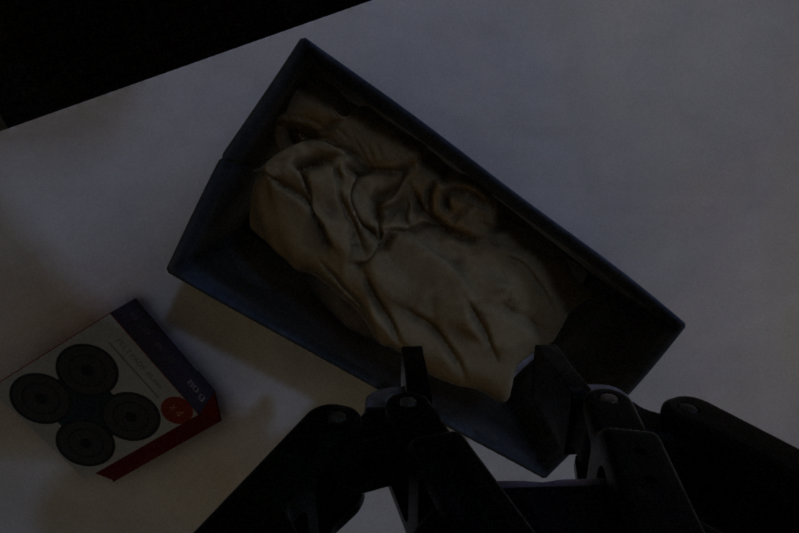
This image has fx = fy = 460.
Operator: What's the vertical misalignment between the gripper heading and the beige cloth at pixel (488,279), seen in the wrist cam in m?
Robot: up: 0.002 m
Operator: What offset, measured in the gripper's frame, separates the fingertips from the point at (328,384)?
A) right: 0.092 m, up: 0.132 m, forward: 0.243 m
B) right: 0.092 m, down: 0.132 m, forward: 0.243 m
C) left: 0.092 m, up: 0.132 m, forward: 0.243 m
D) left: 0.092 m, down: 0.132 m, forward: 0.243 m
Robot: D
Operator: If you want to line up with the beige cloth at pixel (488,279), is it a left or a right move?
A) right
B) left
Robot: A
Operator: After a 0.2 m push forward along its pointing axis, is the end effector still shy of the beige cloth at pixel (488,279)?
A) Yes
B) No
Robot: B
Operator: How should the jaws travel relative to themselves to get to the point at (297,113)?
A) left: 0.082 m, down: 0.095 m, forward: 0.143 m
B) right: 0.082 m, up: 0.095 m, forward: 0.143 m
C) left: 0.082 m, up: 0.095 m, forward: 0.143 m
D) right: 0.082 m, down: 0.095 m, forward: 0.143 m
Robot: C
